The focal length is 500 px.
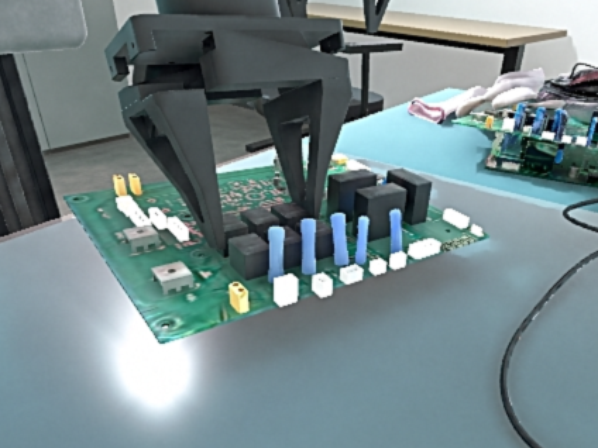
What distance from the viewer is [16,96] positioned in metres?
0.71

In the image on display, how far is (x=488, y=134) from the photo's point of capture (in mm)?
607

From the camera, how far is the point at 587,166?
484mm

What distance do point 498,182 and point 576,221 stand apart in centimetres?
12.9

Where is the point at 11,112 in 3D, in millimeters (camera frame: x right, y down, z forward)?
(-348, -128, 724)

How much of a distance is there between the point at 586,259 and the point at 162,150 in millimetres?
252

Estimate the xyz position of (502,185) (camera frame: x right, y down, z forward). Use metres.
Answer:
(0.197, -0.031, 0.450)

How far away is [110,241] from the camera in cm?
28.3

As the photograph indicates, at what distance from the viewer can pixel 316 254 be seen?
26.5 cm

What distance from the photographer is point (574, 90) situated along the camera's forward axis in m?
0.61

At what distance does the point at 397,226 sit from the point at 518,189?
0.763 ft

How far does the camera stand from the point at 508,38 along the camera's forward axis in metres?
1.80

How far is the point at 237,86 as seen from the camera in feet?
0.81
